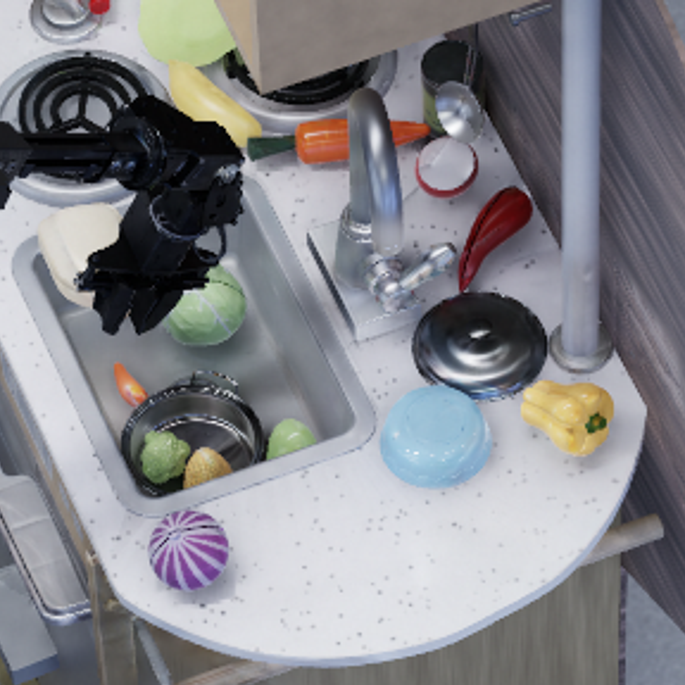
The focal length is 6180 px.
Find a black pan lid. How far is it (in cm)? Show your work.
Position in the image: (488, 367)
Opposite edges: (418, 321), (542, 367)
Size in the image = √((542 - 418)² + (367 - 321)²) = 132 px
Physical size ≈ 9.5 cm
Depth = focal length · physical size / size in the image = 6180 · 9.5 / 132 = 444.8 cm
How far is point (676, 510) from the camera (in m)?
4.301
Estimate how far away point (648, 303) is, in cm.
418.3
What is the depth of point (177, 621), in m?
4.190
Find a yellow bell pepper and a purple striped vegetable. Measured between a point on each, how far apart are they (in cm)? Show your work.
Yellow bell pepper: at (579, 434), depth ≈ 423.0 cm
Purple striped vegetable: at (181, 552), depth ≈ 416.9 cm
Difference in the image plane ≈ 28.1 cm
Depth difference = 423.0 - 416.9 = 6.1 cm
Distance = √(difference in the image plane² + depth difference²) = √(28.1² + 6.1²) = 28.8 cm
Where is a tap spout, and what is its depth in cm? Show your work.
Position in the image: (367, 165)
Opposite edges: (373, 88), (378, 251)
Size in the image = √((378 - 373)² + (251 - 88)²) = 163 px
Physical size ≈ 11.0 cm
Depth = focal length · physical size / size in the image = 6180 · 11.0 / 163 = 417.1 cm
